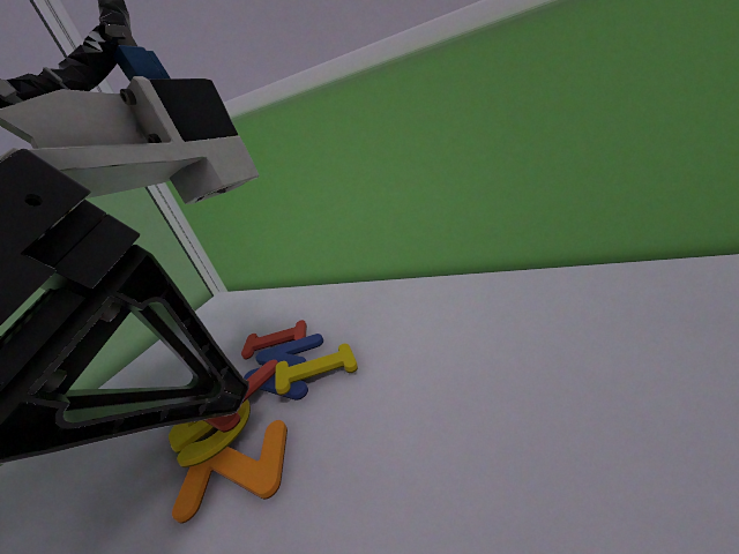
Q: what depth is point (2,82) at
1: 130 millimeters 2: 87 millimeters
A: 2
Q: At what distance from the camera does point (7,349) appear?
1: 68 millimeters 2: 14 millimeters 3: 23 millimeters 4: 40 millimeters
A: 1
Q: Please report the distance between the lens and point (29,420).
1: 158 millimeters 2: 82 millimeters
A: 2
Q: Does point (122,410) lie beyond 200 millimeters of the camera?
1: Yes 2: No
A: 2
